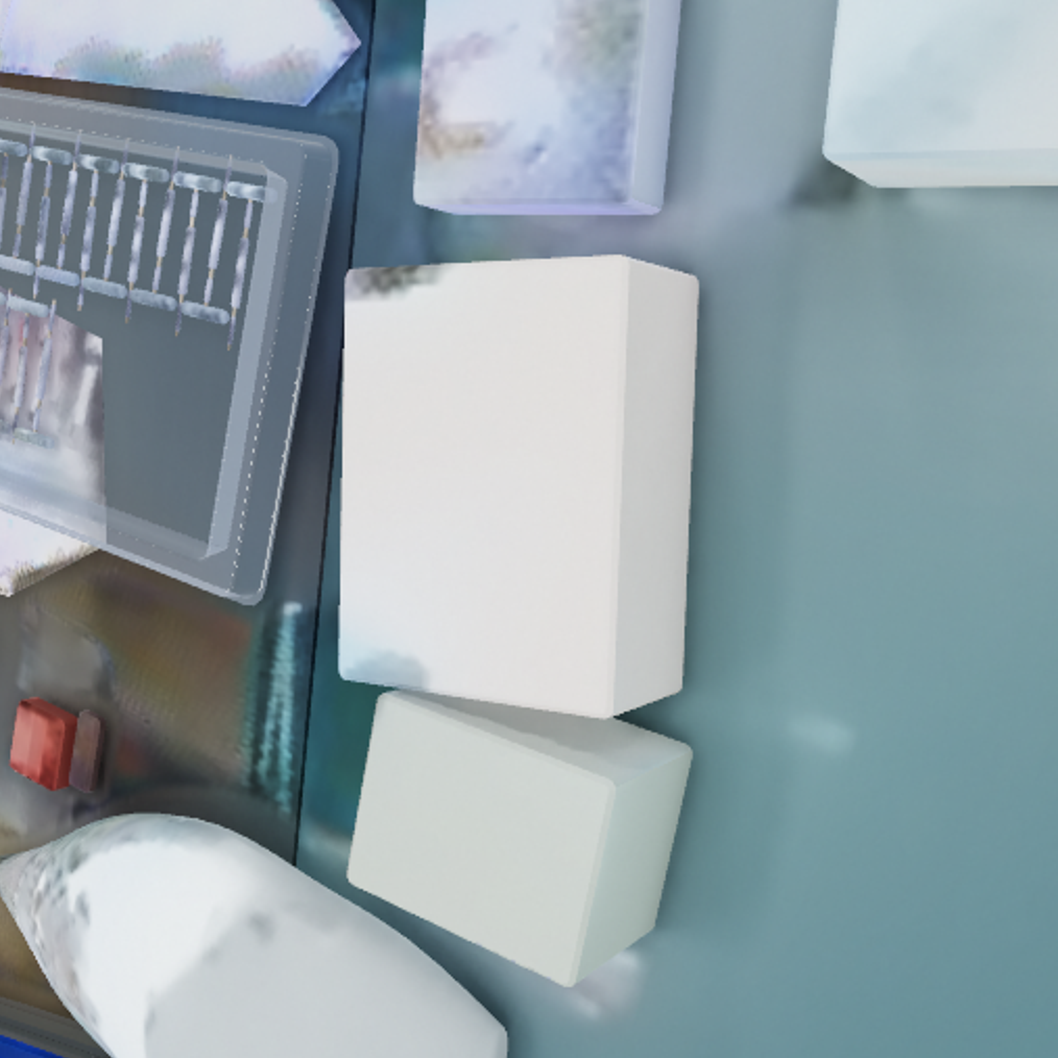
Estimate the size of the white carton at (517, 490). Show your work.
Physical size ≈ 16.9 cm
Edge pixels: (514, 705), (522, 261)
Apparent size = √((522 − 514)² + (705 − 261)²) = 444 px
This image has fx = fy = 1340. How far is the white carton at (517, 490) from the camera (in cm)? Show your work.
Distance from the camera = focal length × physical size ÷ apparent size = 1340 × 16.9 ÷ 444 = 51.0 cm
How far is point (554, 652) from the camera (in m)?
0.51
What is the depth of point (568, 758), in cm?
50.6
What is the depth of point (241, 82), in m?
0.65
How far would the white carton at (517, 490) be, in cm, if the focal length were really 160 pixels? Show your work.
Distance from the camera = focal length × physical size ÷ apparent size = 160 × 16.9 ÷ 444 = 6.1 cm
